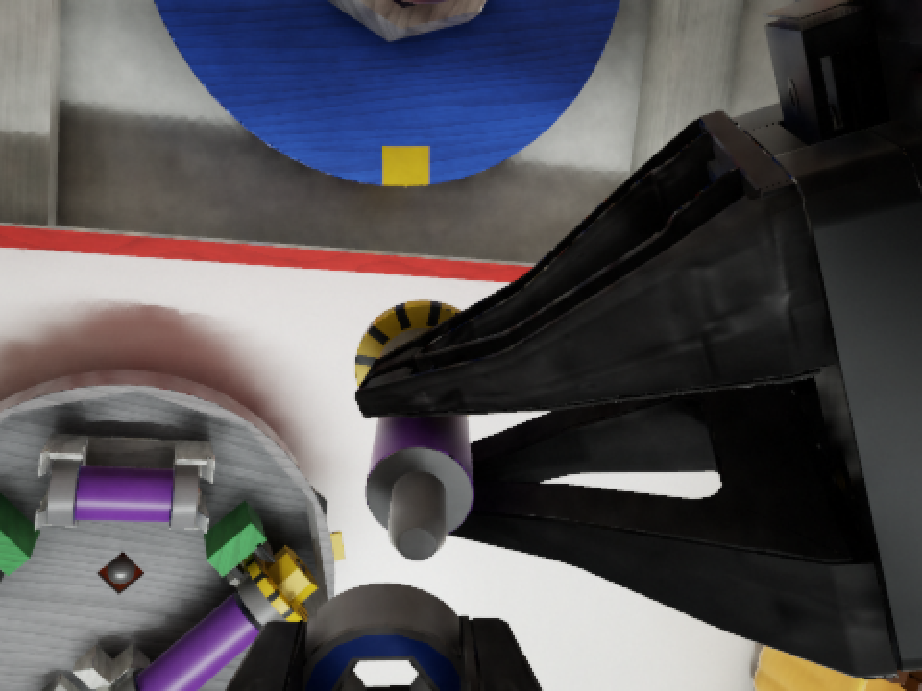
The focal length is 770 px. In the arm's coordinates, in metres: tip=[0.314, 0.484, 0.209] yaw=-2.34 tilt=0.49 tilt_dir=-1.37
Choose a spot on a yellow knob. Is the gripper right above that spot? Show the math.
Yellow knob: pixel (291, 578)
Spot straight below the gripper: (235, 361)
Offset right in the image ~ 0.014 m
Offset up in the image ~ -0.072 m
Image right, in the arm's axes = (cos(yaw), sin(yaw)) = (cos(-2.34), sin(-2.34)) = (-0.696, -0.718)
Image up, in the arm's axes = (-sin(yaw), cos(yaw)) = (0.718, -0.696)
Move = offset right * image right + offset up * image up = 0.014 * (-0.696, -0.718) + (-0.072) * (0.718, -0.696) = (-0.061, 0.040) m
Target = tip + move = (0.314, 0.484) + (-0.061, 0.040) = (0.253, 0.524) m
Distance to move = sqrt((-0.061)**2 + 0.040**2) = 0.073 m
Lined up (within 0.02 m)? 0.073 >= 0.02, so no
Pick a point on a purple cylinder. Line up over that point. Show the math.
Purple cylinder: pixel (417, 515)
Spot straight below the gripper: (235, 361)
Offset right in the image ~ 0.010 m
Offset up in the image ~ 0.011 m (as if seen from straight overhead; perspective puts the point's pixel below the landing spot)
Image right, in the arm's axes = (cos(yaw), sin(yaw)) = (cos(-2.34), sin(-2.34)) = (-0.696, -0.718)
Image up, in the arm's axes = (-sin(yaw), cos(yaw)) = (0.718, -0.696)
Move = offset right * image right + offset up * image up = 0.010 * (-0.696, -0.718) + 0.011 * (0.718, -0.696) = (0.001, -0.015) m
Target = tip + move = (0.314, 0.484) + (0.001, -0.015) = (0.315, 0.469) m
Distance to move = sqrt(0.001**2 + (-0.015)**2) = 0.015 m
Lined up before the move (within 0.02 m)? 0.015 < 0.02, so yes
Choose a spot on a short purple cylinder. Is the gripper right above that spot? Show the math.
Short purple cylinder: pixel (116, 496)
Spot straight below the gripper: (235, 361)
Offset right in the image ~ -0.044 m
Offset up in the image ~ -0.035 m
Image right, in the arm's axes = (cos(yaw), sin(yaw)) = (cos(-2.34), sin(-2.34)) = (-0.696, -0.718)
Image up, in the arm's axes = (-sin(yaw), cos(yaw)) = (0.718, -0.696)
Move = offset right * image right + offset up * image up = -0.044 * (-0.696, -0.718) + (-0.035) * (0.718, -0.696) = (0.005, 0.056) m
Target = tip + move = (0.314, 0.484) + (0.005, 0.056) = (0.319, 0.540) m
Distance to move = sqrt(0.005**2 + 0.056**2) = 0.056 m
Lined up (within 0.02 m)? 0.056 >= 0.02, so no
